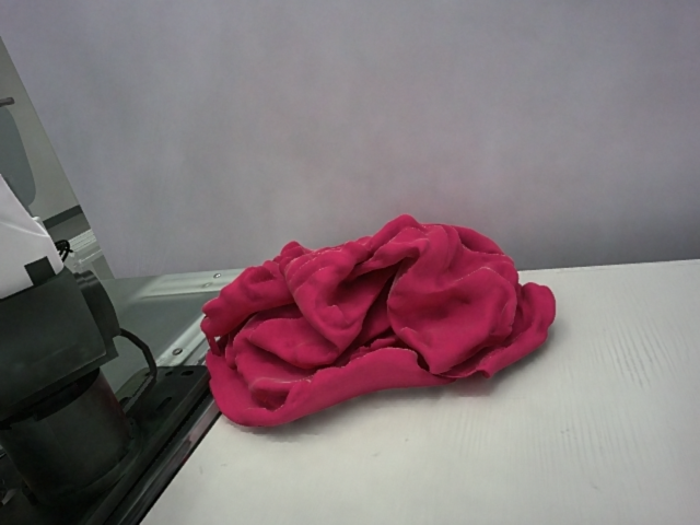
(1) What's the length of the vector from the spot at pixel (338, 15) to the spot at pixel (545, 522) in meters? Leave out the unit.
Solution: 0.411
(2) Which of the spot at pixel (468, 317) or the spot at pixel (255, 229) is the shorter distance from the camera?
Solution: spot at pixel (468, 317)
(3) What's the depth of the spot at pixel (545, 522) in this frame in meters? Leave out the unit.
Solution: 0.235
(4) Depth check: which is nearer the camera, the spot at pixel (196, 413) or the spot at pixel (42, 520)?
Solution: spot at pixel (42, 520)
(5) does the spot at pixel (338, 15) exceed 0.67 m in distance from the camera
Reply YES or NO.
Solution: NO
(6) How far does the spot at pixel (575, 412) lie from the point of view of this shot in meters? Leave out the unit.
Solution: 0.292
